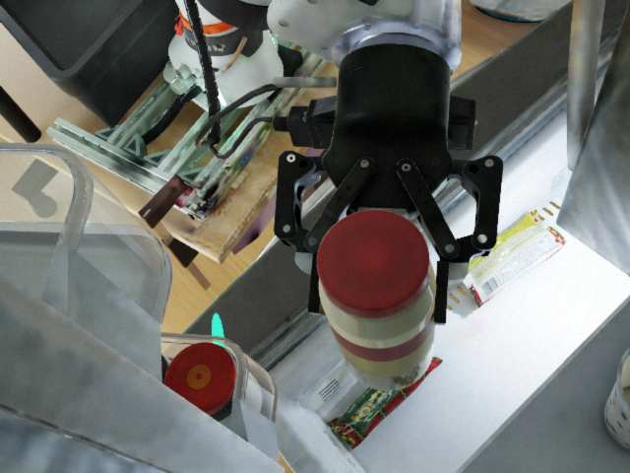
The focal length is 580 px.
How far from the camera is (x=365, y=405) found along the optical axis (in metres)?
0.764

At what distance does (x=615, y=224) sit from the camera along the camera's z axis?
59.8cm

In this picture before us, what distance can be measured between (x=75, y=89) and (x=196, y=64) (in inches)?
7.51

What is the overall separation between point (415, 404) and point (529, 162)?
364 mm

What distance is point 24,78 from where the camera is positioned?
1.196 meters

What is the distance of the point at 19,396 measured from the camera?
205 millimetres

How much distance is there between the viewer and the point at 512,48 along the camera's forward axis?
0.853 metres

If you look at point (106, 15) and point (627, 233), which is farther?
point (106, 15)

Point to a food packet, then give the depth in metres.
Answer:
(533, 236), 0.838 metres

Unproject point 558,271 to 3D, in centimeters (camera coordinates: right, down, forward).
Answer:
(35.1, 5.0, 84.2)

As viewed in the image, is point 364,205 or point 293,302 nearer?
point 364,205

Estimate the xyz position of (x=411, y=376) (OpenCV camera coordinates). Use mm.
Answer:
(69, 100, 418)

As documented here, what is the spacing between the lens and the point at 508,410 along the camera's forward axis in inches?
30.10

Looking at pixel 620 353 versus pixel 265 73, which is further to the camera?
pixel 265 73

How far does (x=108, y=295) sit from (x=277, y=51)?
2.709 ft

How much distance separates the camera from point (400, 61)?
1.169 feet

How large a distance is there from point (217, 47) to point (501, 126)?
1.433ft

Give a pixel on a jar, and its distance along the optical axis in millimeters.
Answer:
(399,349), 354 millimeters

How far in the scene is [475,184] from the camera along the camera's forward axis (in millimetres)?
354
